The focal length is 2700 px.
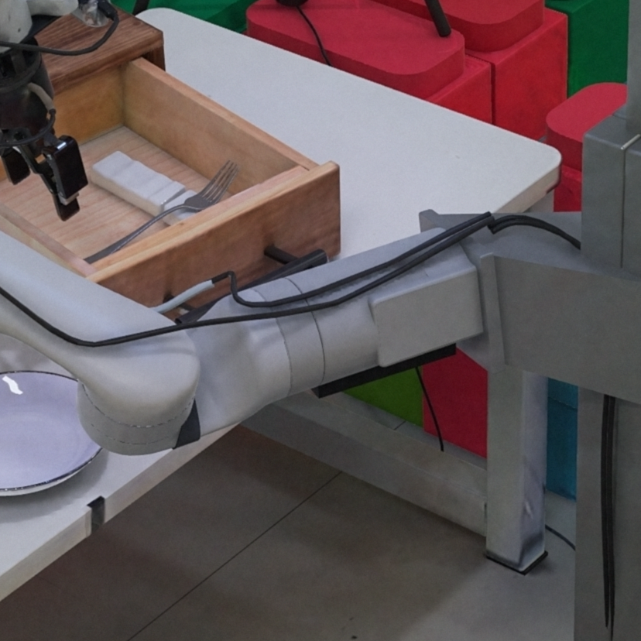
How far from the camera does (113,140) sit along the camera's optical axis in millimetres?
2887

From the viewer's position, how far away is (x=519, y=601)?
312.6cm

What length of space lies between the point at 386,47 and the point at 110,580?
0.710 m

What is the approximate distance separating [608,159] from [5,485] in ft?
2.179

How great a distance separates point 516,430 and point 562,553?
0.695 feet

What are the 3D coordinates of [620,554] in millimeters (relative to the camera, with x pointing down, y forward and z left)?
(200, 2306, -256)

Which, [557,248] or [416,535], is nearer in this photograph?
[557,248]

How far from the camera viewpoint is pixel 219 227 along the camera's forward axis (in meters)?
2.598

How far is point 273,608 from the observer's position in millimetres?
3132

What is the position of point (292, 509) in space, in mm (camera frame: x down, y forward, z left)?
(229, 3284, 34)

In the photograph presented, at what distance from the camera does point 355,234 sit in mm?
2778

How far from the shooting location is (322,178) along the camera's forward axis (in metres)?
2.669

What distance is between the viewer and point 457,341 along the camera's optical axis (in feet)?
7.209

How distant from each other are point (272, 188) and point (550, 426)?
2.362ft

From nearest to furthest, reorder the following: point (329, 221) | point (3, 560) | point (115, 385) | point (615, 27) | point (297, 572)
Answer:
1. point (115, 385)
2. point (3, 560)
3. point (329, 221)
4. point (297, 572)
5. point (615, 27)

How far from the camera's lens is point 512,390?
9.959 ft

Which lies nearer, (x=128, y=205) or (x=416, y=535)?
(x=128, y=205)
